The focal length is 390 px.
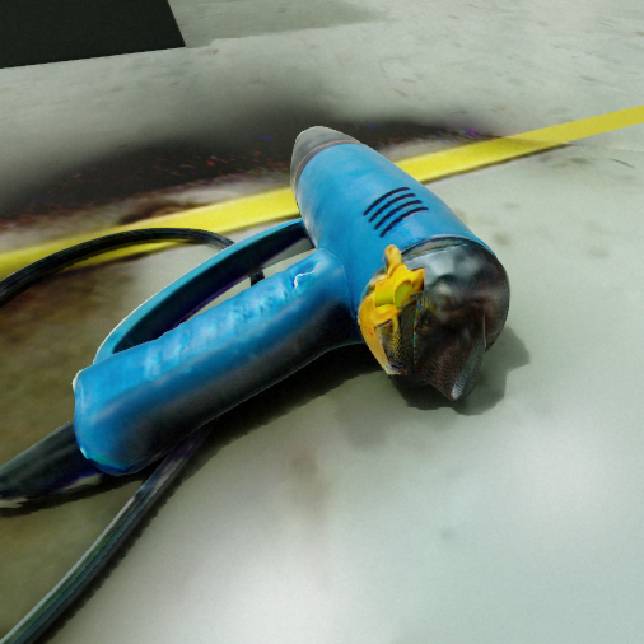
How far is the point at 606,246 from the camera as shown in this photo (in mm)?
232

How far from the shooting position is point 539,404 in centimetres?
16.0

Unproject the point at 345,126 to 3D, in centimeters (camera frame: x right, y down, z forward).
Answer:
(5.0, -21.4, 48.2)

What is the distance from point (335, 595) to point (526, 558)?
7.1 centimetres

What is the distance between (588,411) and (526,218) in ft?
0.598

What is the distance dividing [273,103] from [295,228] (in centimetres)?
38.4

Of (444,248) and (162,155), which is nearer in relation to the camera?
(444,248)

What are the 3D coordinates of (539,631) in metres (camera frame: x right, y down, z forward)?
(0.073, 0.104, 0.099)

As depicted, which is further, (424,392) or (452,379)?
(424,392)

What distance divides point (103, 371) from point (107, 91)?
0.639m

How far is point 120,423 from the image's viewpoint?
17.4cm

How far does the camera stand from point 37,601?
0.546 ft

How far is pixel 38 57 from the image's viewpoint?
2.906 feet

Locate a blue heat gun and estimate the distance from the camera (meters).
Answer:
(387, 250), 0.157 meters

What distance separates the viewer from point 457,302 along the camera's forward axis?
0.521 ft

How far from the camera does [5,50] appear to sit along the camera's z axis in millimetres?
876

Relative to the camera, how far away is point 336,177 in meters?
0.224

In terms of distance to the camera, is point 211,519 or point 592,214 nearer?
point 211,519
